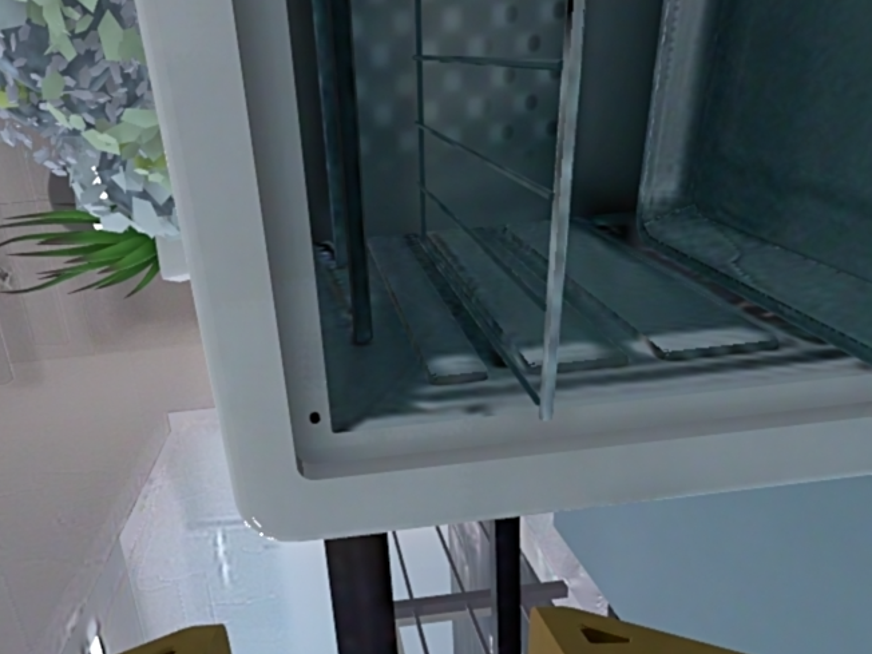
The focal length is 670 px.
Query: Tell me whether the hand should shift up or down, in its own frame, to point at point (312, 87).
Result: up
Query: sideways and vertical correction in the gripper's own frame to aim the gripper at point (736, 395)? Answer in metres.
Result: 0.109 m to the right, 0.015 m down
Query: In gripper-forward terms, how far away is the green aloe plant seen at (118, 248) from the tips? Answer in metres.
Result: ~0.270 m
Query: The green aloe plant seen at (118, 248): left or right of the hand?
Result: left
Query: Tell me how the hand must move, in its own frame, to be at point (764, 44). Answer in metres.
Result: 0.145 m to the right, 0.078 m up, 0.212 m forward
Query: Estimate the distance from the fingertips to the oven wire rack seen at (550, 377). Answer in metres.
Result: ~0.106 m
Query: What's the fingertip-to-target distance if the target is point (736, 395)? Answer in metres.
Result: ~0.156 m
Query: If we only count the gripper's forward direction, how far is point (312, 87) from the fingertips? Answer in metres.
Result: ~0.320 m
